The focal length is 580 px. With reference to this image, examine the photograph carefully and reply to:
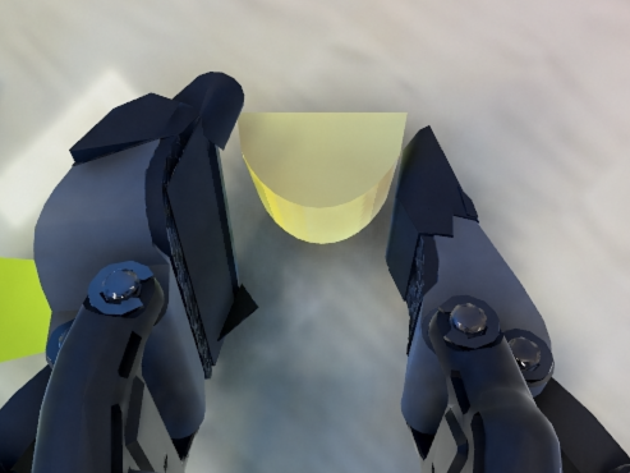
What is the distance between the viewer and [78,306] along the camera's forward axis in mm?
93

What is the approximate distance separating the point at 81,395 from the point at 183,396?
3.3cm

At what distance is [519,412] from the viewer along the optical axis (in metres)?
0.068

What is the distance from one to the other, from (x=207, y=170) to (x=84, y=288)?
0.093ft

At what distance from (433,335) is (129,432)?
4.3cm

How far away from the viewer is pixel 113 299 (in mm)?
77

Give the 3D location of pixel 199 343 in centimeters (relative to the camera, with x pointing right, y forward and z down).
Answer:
(-2.2, 11.3, 2.1)

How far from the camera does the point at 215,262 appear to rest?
116 mm

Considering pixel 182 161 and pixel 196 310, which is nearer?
pixel 182 161

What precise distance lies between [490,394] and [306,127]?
0.064m

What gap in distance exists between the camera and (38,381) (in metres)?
0.089

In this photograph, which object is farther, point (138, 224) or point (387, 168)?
point (387, 168)

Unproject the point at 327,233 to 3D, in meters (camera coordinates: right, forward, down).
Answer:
(0.003, 0.132, -0.001)

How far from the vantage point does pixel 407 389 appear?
0.334 feet

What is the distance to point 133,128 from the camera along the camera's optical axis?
0.088 meters

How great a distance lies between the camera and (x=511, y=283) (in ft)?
0.325
